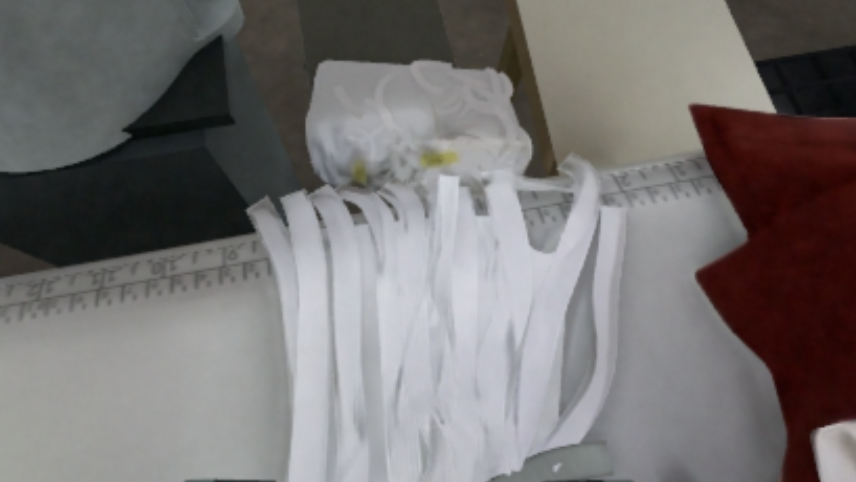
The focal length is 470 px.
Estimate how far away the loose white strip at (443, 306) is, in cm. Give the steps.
True size ≈ 9.3 cm
Edges: (442, 410), (445, 176)
Size in pixels = √((445 - 442)² + (410 - 176)²) = 234 px
Distance from the camera = focal length × true size / size in pixels = 470 × 9.3 / 234 = 18.7 cm
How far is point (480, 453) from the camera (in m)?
0.162
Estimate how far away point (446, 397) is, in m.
0.166
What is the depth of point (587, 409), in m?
0.178
